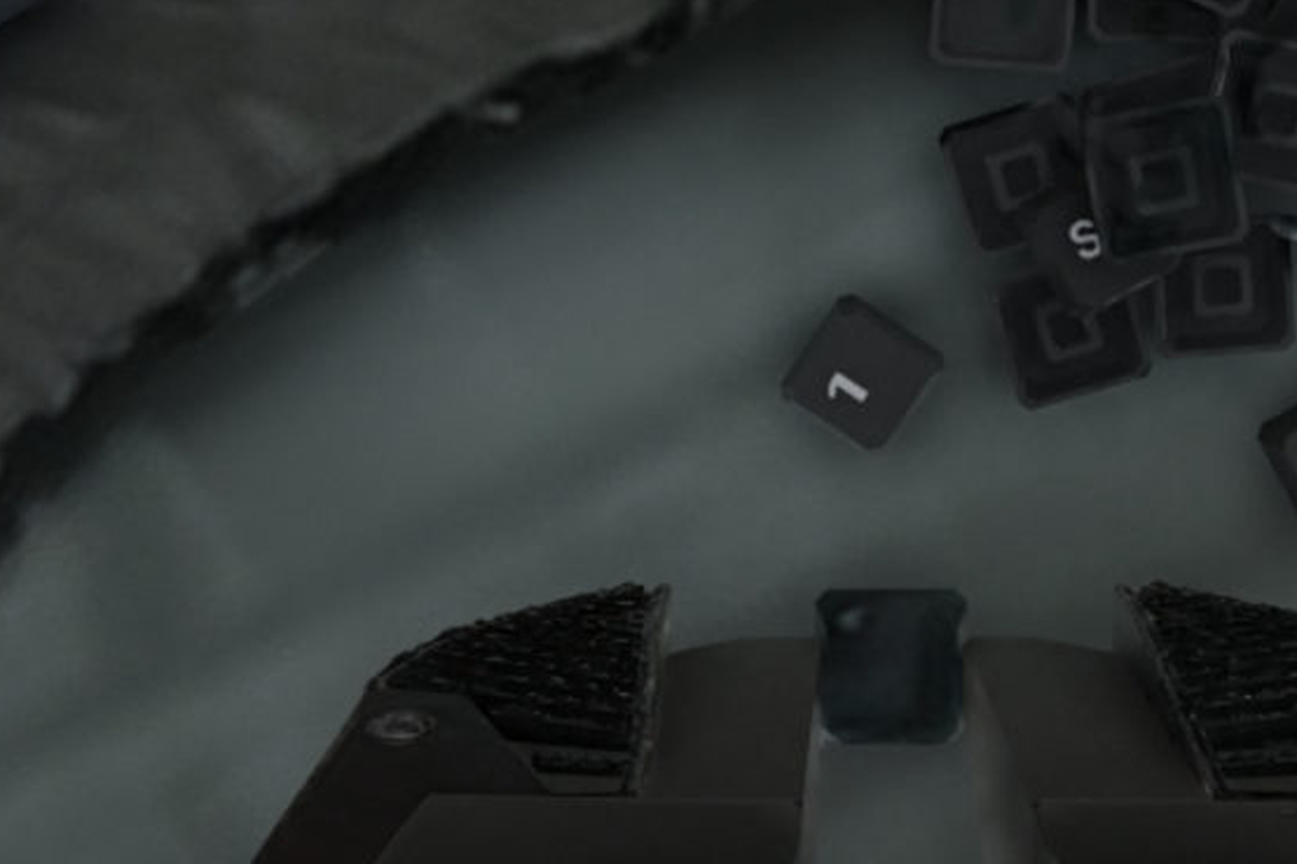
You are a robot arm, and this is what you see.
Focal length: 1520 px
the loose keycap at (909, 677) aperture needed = 1.5cm
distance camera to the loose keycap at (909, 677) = 16.7cm
